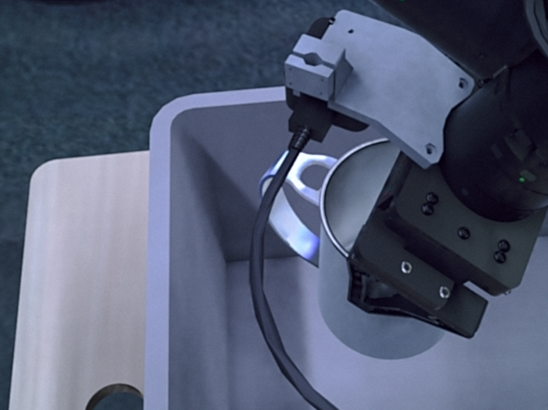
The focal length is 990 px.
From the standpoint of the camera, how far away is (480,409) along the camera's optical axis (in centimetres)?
72.3

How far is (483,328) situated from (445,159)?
1.204 feet

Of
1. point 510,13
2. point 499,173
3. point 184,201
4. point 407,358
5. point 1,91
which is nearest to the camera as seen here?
point 510,13

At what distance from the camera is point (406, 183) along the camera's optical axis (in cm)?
41.8

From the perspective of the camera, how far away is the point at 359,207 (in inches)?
22.11

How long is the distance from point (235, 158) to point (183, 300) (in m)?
0.132

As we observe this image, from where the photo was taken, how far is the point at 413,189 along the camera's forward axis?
418mm

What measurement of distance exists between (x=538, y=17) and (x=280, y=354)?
14.7cm

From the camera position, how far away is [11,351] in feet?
4.829

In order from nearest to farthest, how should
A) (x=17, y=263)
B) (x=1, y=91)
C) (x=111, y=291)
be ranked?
(x=111, y=291), (x=17, y=263), (x=1, y=91)

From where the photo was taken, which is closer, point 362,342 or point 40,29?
point 362,342

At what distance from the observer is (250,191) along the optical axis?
0.746 metres

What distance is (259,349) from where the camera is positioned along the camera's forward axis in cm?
76.3

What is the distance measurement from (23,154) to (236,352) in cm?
102.5

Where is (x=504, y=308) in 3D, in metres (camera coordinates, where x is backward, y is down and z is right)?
(-0.769, 0.081, 0.180)

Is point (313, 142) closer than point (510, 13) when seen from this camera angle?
No

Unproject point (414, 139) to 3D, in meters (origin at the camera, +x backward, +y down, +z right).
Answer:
(-0.417, -0.028, 0.059)

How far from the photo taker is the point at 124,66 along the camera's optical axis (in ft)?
5.862

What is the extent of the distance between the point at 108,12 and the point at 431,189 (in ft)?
5.050

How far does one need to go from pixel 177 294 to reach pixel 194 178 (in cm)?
12.8

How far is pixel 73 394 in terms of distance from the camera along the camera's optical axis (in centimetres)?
75.9

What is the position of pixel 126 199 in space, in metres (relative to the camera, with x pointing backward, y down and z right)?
(-0.861, -0.005, -0.128)

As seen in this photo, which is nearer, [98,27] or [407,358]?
[407,358]
